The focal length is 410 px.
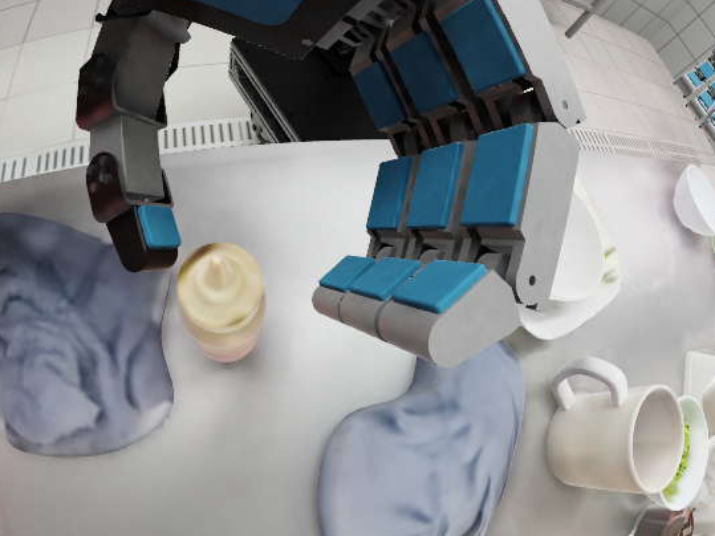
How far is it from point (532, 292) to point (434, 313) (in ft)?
0.104

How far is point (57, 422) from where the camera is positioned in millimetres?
184

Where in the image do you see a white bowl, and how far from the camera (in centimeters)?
(693, 206), 41.7 centimeters

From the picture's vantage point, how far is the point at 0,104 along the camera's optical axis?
974 mm

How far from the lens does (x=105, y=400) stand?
198 millimetres

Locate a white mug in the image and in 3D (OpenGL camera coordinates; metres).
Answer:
(621, 458), at (0.177, -0.126, -0.216)

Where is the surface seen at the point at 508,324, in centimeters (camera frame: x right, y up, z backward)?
(4.1, -1.5, -10.5)

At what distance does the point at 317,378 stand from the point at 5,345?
20.1cm

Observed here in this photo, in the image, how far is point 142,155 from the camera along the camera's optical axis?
0.511ft

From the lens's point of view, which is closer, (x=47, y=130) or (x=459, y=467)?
(x=459, y=467)

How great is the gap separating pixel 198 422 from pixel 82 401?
7.2 centimetres

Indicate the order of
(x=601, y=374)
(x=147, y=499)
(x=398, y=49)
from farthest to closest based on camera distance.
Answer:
(x=601, y=374) > (x=147, y=499) > (x=398, y=49)

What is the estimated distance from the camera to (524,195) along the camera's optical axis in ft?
0.343

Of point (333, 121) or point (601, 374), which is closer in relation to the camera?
point (601, 374)

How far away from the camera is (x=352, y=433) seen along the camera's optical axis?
238 mm

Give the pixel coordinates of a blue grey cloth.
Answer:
(413, 469)

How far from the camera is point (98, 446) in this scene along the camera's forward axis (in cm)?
19.5

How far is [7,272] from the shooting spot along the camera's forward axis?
186mm

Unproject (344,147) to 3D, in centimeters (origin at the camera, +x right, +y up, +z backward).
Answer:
(-1.1, 9.6, -32.2)

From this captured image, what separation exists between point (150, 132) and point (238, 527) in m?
0.228
